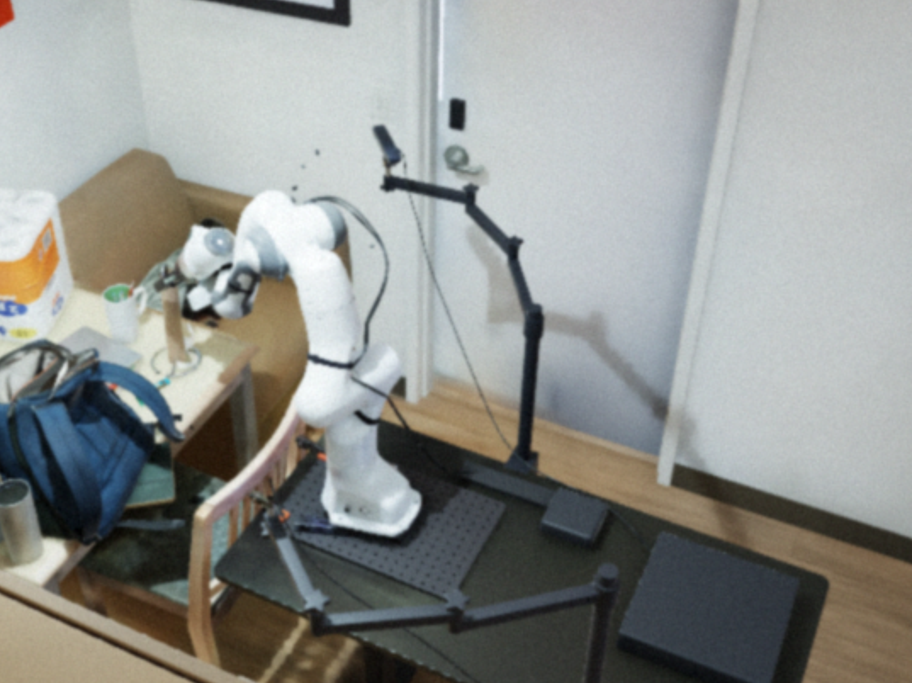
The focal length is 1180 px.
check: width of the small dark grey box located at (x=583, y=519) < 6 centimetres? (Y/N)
N
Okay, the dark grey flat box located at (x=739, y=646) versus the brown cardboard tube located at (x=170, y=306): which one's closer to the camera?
the dark grey flat box
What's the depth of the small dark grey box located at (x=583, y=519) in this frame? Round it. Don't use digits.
two hundred sixty-three centimetres
